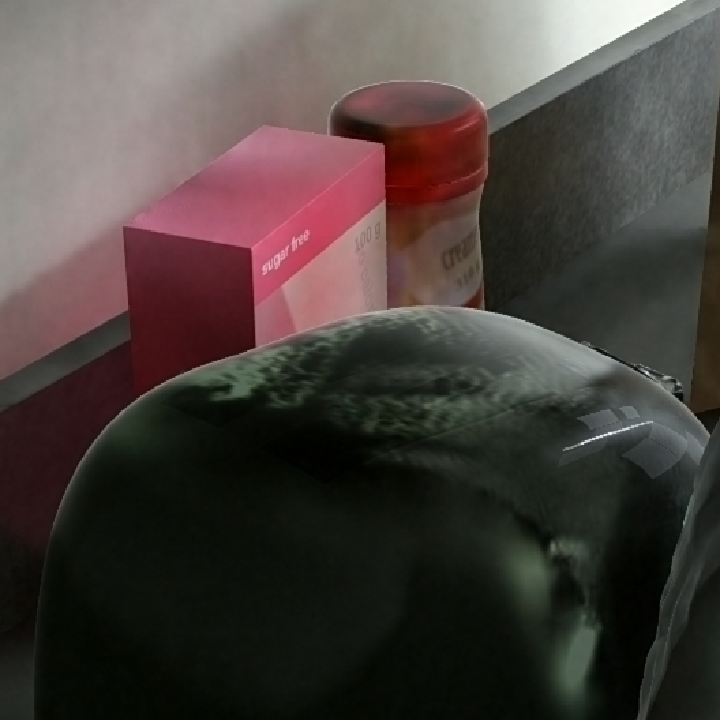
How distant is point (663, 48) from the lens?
1.401 m

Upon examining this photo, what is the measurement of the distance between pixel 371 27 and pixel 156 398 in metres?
0.406

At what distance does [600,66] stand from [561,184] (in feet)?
0.226

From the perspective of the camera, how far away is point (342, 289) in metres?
1.061

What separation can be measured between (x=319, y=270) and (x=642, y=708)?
0.352 meters

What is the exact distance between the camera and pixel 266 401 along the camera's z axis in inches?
32.45

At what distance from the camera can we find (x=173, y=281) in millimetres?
1001

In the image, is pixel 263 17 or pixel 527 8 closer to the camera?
pixel 263 17

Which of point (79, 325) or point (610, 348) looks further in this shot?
point (610, 348)

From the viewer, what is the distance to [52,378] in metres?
1.040

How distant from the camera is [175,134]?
1097mm

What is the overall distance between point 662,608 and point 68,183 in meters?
0.397

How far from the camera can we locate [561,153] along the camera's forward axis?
1336 mm

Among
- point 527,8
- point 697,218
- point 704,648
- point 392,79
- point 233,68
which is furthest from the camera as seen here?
point 697,218

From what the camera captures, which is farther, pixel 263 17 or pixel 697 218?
pixel 697 218

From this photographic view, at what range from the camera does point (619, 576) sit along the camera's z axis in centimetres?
82.2

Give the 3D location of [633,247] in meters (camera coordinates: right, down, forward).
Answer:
(0.149, -0.061, 1.387)

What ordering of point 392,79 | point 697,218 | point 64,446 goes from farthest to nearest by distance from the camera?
point 697,218 > point 392,79 > point 64,446

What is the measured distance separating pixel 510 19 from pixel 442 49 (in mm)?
62

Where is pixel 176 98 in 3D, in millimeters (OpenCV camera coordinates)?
(-79, -112, 1092)

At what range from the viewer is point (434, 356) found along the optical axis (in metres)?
0.850

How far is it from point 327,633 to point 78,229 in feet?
1.092

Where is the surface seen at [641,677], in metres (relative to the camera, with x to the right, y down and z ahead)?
(0.093, 0.105, 0.840)
